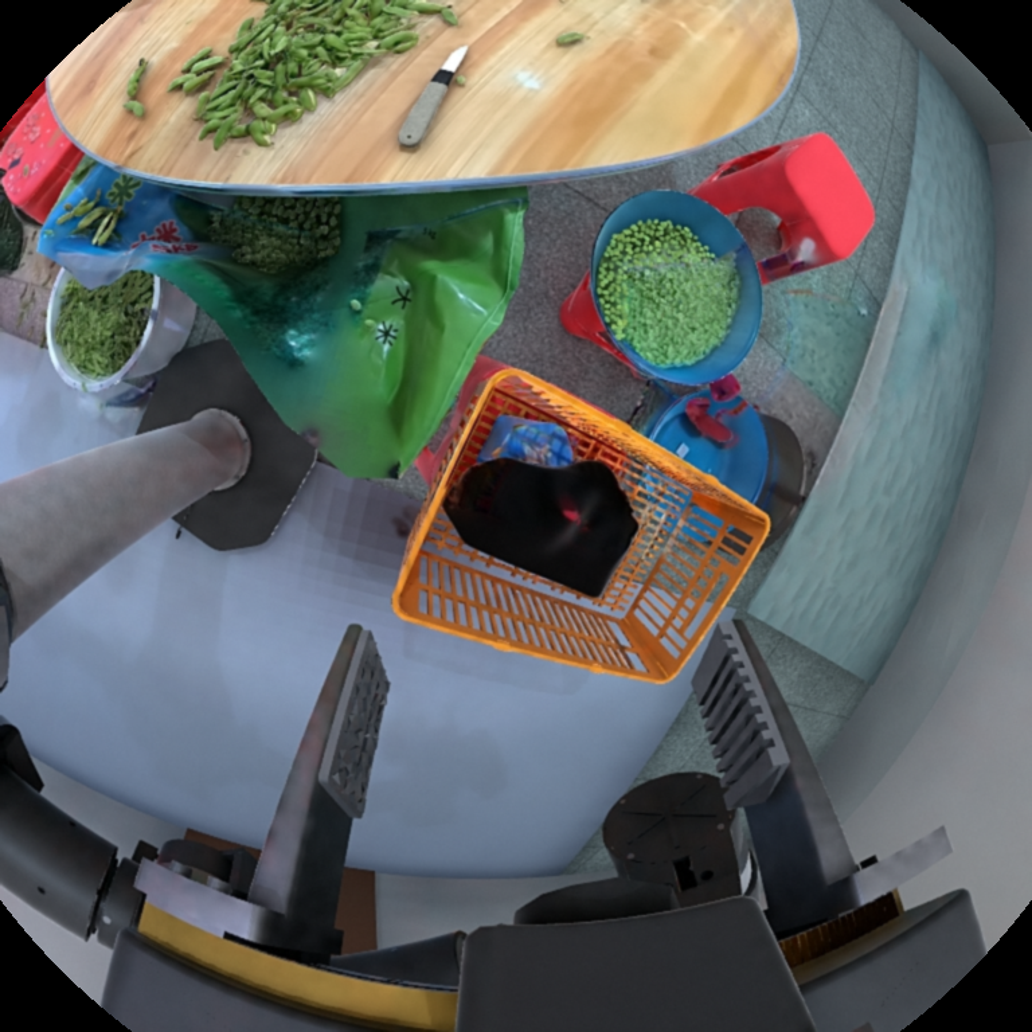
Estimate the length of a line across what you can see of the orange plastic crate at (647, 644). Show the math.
Actual size ≈ 33.5 cm
Edges: (525, 654), (635, 432)
Size in the image = √((635 − 525)² + (654 − 432)²) = 248 px
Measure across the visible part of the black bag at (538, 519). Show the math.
Actual size ≈ 16.4 cm
Edges: (519, 568), (560, 466)
Size in the image = √((560 − 519)² + (568 − 466)²) = 110 px
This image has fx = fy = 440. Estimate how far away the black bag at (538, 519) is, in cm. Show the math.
Depth = focal length × actual size / size in the image = 440 × 16.4 / 110 = 65.6 cm
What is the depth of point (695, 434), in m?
1.263
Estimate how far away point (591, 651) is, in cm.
67.4
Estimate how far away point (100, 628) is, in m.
1.039
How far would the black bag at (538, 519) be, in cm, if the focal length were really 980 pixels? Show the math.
Depth = focal length × actual size / size in the image = 980 × 16.4 / 110 = 146.1 cm
